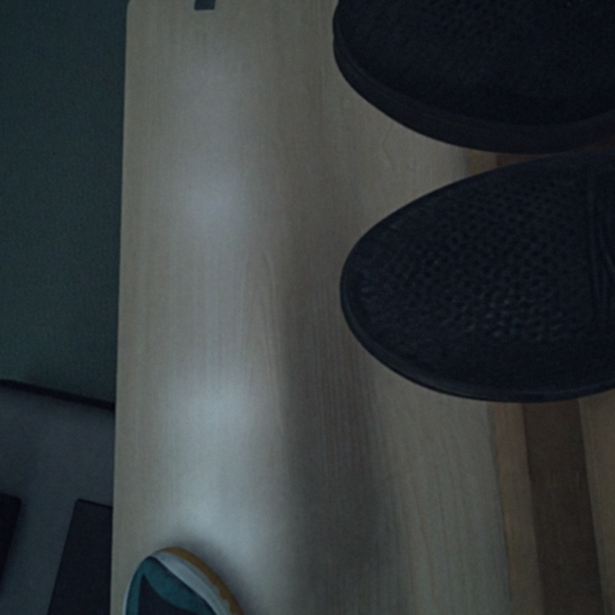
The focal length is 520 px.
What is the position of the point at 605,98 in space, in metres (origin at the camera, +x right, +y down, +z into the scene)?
(0.122, -0.085, 0.210)

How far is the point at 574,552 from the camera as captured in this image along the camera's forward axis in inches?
14.87

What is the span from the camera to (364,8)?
0.21 meters

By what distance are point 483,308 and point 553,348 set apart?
2.7 centimetres

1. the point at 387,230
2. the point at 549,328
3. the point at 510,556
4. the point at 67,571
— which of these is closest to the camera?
the point at 549,328

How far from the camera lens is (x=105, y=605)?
2.589 ft

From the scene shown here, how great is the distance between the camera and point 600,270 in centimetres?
16.2

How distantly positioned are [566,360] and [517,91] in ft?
0.36

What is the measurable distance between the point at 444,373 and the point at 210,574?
297mm

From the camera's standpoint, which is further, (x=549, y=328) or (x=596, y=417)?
(x=596, y=417)

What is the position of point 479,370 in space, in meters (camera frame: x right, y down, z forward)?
(0.063, 0.023, 0.187)

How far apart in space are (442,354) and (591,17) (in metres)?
0.14

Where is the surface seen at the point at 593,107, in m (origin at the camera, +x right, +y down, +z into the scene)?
(0.119, -0.083, 0.214)

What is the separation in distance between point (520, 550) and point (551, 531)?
0.03m

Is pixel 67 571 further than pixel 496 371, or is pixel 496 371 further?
pixel 67 571

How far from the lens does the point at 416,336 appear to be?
0.612ft

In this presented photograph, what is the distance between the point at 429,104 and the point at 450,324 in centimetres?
10.3

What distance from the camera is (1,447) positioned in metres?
0.86

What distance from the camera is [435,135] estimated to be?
24.1 centimetres

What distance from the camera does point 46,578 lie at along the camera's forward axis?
815 millimetres

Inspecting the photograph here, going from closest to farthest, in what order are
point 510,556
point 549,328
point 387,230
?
point 549,328, point 387,230, point 510,556

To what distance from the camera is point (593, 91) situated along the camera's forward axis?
0.21 m

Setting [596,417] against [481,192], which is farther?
[596,417]
